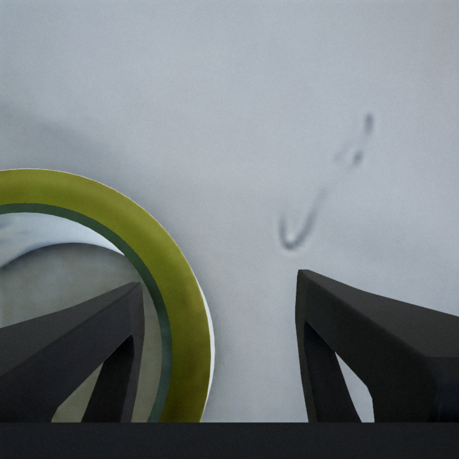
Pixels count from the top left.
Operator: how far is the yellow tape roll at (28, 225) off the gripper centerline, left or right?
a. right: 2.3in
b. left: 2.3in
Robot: b
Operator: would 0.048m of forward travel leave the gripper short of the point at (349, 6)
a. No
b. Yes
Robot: b
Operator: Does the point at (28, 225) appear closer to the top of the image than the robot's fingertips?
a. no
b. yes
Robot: b
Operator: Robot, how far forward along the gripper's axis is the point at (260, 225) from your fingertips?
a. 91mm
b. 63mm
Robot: b
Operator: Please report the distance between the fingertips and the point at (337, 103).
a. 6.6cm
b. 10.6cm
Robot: b
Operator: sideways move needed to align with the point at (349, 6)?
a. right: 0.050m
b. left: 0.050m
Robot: a
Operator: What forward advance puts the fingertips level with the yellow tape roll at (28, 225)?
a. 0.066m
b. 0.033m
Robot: b
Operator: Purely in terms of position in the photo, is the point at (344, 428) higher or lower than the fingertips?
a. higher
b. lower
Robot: b
